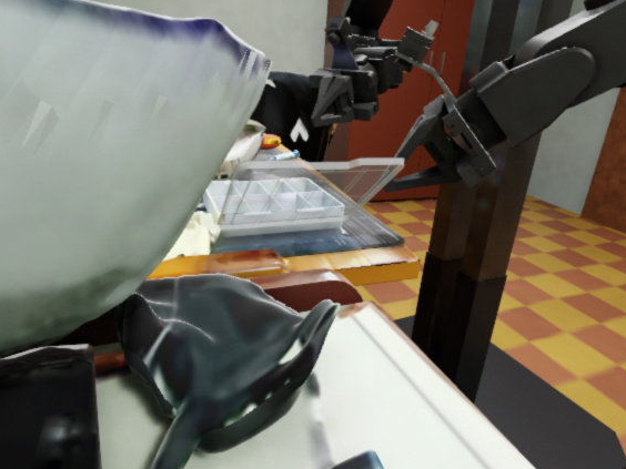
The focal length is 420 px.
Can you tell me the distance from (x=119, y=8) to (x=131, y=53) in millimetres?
13

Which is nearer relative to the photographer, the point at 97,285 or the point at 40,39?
the point at 40,39

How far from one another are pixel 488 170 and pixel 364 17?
2.253 feet

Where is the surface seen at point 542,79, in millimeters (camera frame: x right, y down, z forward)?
(181, -123, 329)

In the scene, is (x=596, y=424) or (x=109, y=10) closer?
(x=109, y=10)

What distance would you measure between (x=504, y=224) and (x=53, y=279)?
0.78 meters

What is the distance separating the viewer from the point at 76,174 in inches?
3.77

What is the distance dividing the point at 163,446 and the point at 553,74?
35.9cm

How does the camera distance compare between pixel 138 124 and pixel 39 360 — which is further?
pixel 39 360

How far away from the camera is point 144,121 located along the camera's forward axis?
106mm

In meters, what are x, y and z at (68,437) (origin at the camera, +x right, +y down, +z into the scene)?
(-0.082, 0.068, 0.143)

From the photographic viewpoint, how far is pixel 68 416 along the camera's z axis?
0.501 feet

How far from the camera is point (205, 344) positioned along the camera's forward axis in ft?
0.53

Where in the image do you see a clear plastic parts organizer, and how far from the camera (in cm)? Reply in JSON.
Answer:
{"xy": [259, 183], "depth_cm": 30.2}

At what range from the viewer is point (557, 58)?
1.050ft

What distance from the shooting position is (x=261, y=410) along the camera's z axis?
14.6 centimetres

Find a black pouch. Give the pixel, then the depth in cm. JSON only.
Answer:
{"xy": [219, 323], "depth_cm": 18.3}

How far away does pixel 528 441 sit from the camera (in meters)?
0.89

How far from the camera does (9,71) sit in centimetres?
8.7
